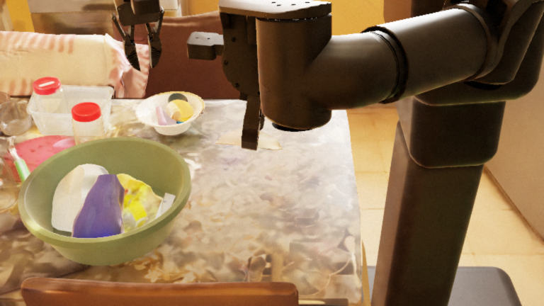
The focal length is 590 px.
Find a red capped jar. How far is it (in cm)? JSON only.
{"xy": [43, 105], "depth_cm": 126.7}
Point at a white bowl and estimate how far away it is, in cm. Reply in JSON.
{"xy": [147, 111], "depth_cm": 133.3}
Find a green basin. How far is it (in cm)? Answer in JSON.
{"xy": [119, 157], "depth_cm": 114.7}
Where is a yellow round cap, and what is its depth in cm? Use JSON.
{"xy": [185, 110], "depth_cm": 131.9}
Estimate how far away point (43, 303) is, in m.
0.80
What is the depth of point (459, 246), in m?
1.17
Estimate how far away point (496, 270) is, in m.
1.61
